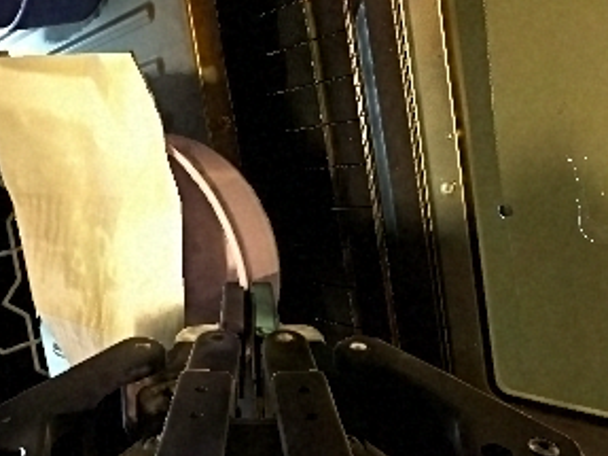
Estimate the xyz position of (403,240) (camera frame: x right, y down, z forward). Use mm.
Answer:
(72, 8, 457)

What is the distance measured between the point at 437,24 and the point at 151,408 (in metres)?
0.33

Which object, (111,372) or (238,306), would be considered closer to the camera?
(111,372)

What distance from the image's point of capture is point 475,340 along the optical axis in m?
0.44

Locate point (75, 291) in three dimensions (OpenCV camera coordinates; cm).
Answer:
(-9.0, 2.5, 23.2)

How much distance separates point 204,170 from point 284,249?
354 mm

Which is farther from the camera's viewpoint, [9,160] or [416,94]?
[416,94]

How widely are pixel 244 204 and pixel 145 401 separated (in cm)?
8.3

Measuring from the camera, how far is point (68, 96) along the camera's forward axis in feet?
0.68

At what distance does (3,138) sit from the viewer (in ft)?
0.72

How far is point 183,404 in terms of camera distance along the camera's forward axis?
12.4 centimetres

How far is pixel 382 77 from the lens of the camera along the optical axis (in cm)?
43.4

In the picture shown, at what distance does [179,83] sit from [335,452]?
23.2 centimetres

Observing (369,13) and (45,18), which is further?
(369,13)

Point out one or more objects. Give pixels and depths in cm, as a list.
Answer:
- white cloth [79,160]: 21.5 cm

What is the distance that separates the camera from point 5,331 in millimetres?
640

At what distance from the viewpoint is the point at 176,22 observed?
0.29 metres

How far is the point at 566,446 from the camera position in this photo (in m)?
0.12
